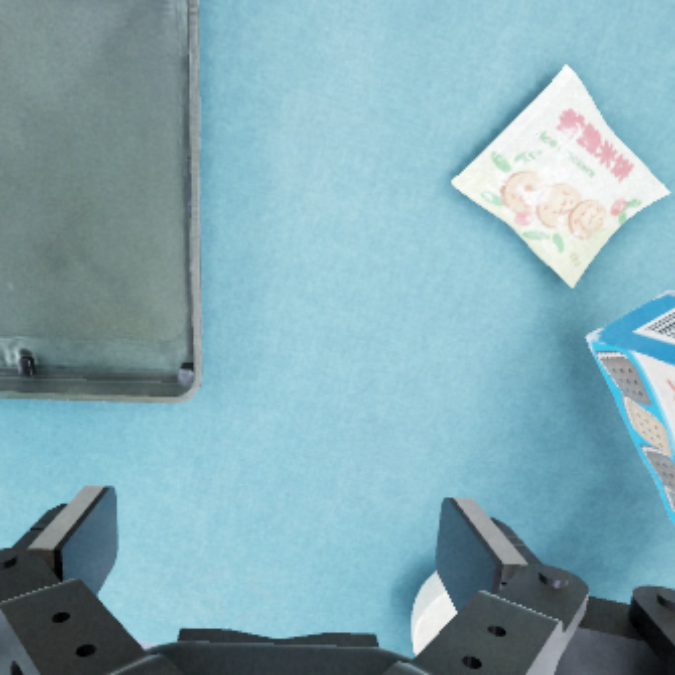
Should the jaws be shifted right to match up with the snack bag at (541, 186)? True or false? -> true
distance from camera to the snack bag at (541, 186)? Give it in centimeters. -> 35.4 cm
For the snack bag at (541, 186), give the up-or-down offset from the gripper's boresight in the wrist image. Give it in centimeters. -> up 11.7 cm
